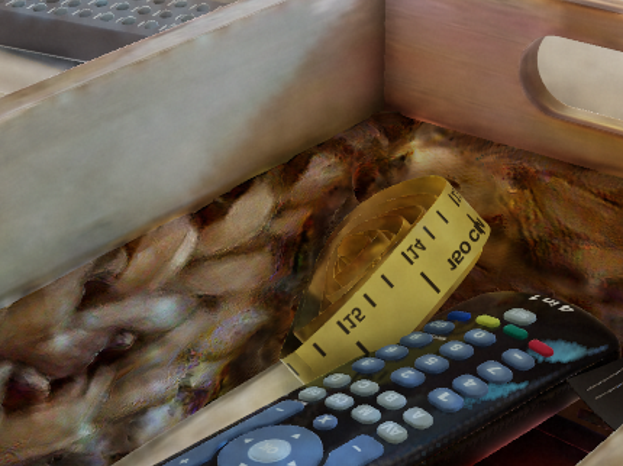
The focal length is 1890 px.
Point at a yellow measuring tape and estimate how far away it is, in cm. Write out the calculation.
Location: (374, 300)
Opposite edges: (288, 367), (460, 195)
Apparent size = sqrt((460 - 288)**2 + (367 - 195)**2) = 243 px
Actual size ~ 6.7 cm
Depth = focal length * actual size / apparent size = 1890 * 6.7 / 243 = 52.1 cm
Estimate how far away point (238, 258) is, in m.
0.51
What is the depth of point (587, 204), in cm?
51.6
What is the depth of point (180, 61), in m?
0.48
